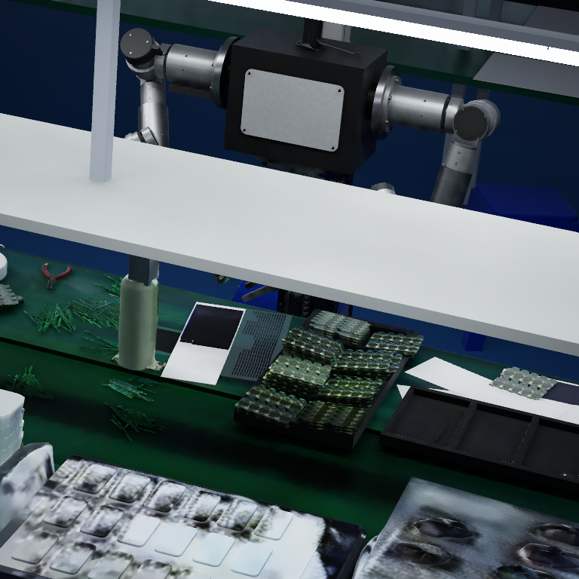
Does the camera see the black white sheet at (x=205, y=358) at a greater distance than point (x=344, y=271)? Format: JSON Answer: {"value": true}
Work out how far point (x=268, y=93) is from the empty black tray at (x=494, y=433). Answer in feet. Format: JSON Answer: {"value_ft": 3}
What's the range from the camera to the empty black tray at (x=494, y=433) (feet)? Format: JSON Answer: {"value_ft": 10}
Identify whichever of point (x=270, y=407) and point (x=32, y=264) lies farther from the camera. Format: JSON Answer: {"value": "point (x=32, y=264)"}
